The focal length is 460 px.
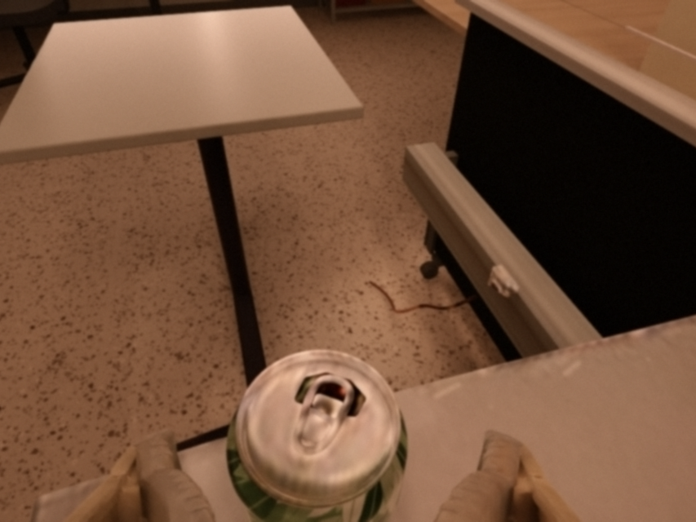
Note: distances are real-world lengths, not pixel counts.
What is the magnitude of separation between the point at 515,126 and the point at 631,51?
381 millimetres

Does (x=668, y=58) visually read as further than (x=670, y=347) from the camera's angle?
Yes

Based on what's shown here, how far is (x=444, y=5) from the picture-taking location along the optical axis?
1.358 meters

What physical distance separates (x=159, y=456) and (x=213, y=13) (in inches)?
56.29

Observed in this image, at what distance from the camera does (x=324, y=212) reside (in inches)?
72.23

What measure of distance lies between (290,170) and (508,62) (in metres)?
1.232

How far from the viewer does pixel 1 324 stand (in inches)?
55.18

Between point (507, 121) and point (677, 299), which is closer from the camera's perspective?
point (677, 299)

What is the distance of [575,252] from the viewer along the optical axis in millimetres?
886

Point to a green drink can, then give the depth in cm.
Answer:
(325, 464), 14.0 cm

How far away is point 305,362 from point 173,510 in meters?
0.075

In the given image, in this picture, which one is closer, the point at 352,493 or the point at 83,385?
the point at 352,493

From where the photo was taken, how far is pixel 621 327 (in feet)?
2.663

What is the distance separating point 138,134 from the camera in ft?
2.585

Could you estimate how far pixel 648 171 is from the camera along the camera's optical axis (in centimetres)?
70.2

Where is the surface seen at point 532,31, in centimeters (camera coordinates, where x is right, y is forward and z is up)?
(33.5, 84.1, 41.8)

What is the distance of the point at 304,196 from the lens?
6.264 feet

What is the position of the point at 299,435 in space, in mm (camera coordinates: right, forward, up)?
(-15, 143, -55)
